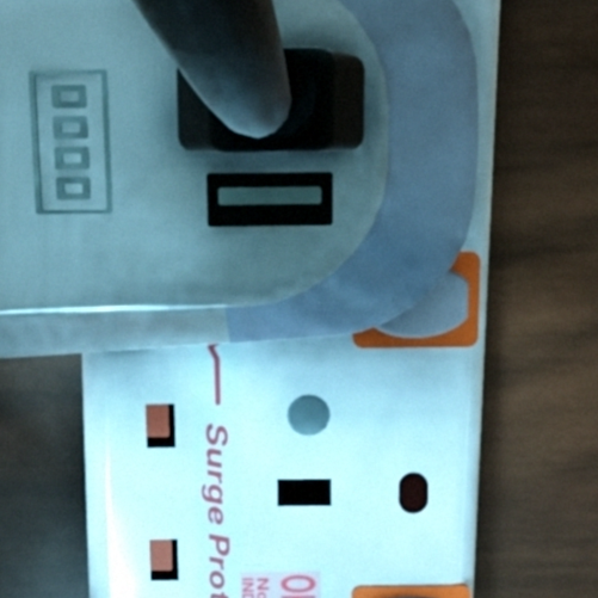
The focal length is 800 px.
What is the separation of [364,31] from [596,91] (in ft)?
0.252

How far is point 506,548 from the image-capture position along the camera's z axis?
0.520 ft

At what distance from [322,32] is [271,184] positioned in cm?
1.6

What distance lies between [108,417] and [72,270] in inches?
1.76

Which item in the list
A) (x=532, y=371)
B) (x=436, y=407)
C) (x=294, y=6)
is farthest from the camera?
(x=532, y=371)

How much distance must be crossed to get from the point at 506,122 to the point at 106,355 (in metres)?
0.080

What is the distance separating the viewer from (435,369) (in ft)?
0.411

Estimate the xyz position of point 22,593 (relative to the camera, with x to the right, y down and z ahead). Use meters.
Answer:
(-0.054, 0.057, 0.156)

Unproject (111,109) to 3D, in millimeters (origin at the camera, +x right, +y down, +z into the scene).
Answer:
(-20, -20, 82)

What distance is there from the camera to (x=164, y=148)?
8.3 centimetres

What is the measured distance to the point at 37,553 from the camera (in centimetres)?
15.4

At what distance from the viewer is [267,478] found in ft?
0.418

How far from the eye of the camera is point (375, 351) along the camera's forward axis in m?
0.124

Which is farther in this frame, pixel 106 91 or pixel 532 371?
pixel 532 371

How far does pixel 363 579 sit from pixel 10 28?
98mm

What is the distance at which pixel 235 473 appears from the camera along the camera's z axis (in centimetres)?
12.7

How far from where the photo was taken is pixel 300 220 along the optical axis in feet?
0.276

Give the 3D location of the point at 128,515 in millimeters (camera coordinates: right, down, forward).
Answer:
(-27, 34, 128)

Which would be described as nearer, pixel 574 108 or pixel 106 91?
pixel 106 91

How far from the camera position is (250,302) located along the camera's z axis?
3.40 inches

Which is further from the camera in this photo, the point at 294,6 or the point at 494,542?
the point at 494,542

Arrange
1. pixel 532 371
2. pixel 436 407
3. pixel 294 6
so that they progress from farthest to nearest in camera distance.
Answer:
pixel 532 371 → pixel 436 407 → pixel 294 6

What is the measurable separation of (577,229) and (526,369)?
0.027m
